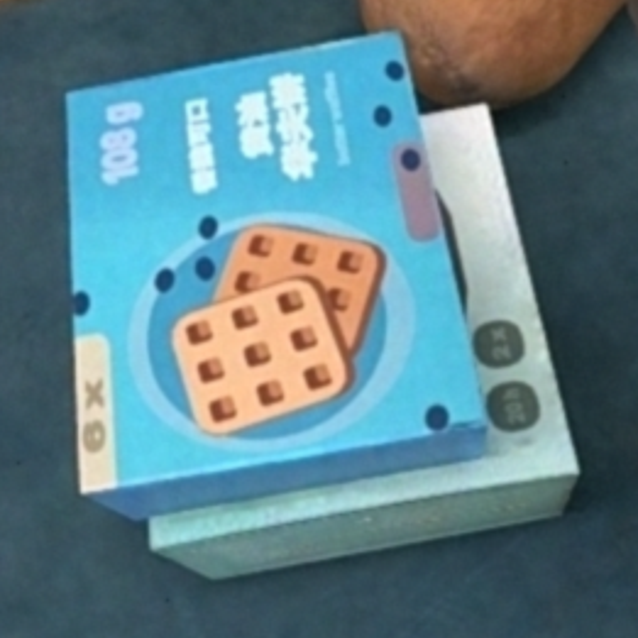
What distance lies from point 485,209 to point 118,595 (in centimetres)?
24.4

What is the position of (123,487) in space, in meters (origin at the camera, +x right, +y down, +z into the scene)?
(-0.063, 0.054, 0.319)

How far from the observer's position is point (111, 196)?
1.174 feet

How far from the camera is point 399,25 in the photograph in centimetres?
43.9

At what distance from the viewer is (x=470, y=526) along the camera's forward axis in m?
0.43

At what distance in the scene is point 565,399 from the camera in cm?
45.6

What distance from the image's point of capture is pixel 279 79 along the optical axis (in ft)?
1.20

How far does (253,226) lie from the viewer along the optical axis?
346mm

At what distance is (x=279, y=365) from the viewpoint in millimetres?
325

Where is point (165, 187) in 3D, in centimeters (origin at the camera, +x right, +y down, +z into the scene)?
(-5.7, -4.9, 35.6)

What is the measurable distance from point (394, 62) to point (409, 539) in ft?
0.68

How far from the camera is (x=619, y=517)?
0.43 m

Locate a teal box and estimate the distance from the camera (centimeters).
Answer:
(502, 492), 36.4 centimeters

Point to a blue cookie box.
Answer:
(319, 304)
